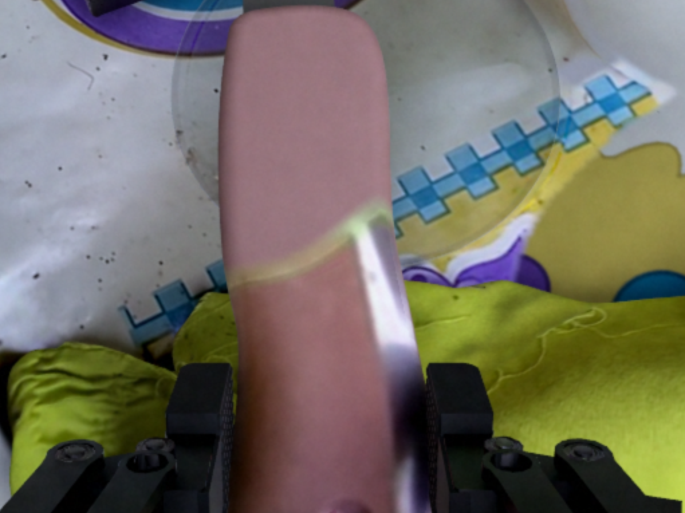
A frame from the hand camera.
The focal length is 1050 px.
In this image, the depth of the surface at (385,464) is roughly 6.3 in.
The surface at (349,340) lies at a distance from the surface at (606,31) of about 8.5 in.
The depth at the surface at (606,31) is 13.5 in.
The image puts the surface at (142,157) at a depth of 12.8 in.
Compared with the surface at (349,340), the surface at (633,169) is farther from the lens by 6.3 in.
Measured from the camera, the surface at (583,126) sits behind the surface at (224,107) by 5.9 in.
